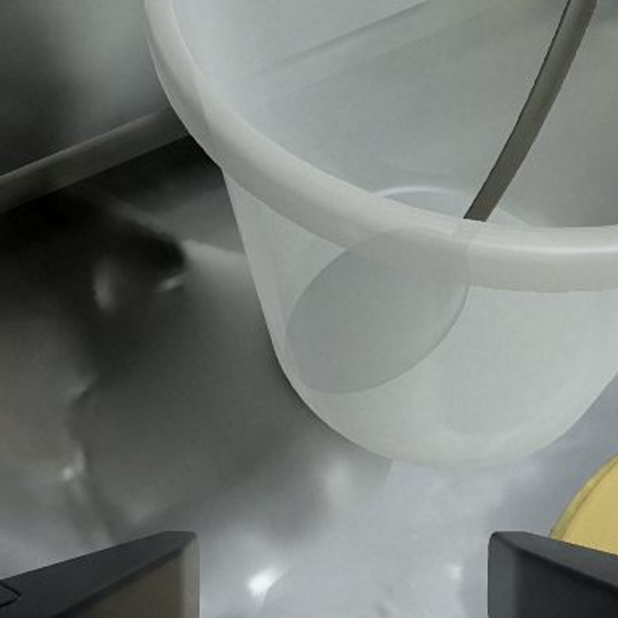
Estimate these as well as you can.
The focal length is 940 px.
[INFO] gripper approach offset of the point at <32, 256>: 15 centimetres.
[INFO] offset from gripper axis to the metal spoon: 5 centimetres right, 8 centimetres up.
[INFO] sideways and up-down fingertip shift to the point at <32, 256>: 8 centimetres left, 3 centimetres up.
[INFO] lateral gap from the jaws to the yellow dough round at <583, 494>: 6 centimetres right.
[INFO] the yellow dough round at <583, 494> offset from the fingertips along pointing direction: 10 centimetres.
